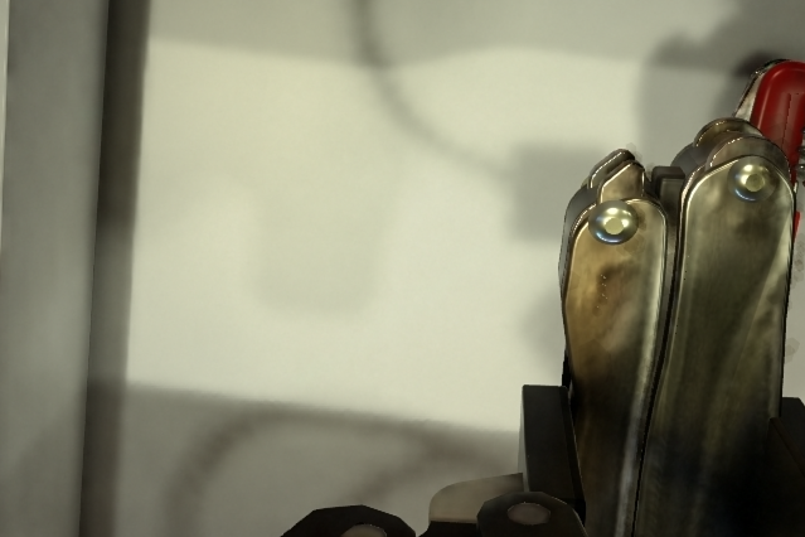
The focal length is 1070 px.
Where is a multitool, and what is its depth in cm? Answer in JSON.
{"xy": [709, 383], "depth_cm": 15.4}
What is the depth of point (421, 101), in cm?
31.6
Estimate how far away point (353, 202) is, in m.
0.322
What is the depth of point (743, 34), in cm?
31.4
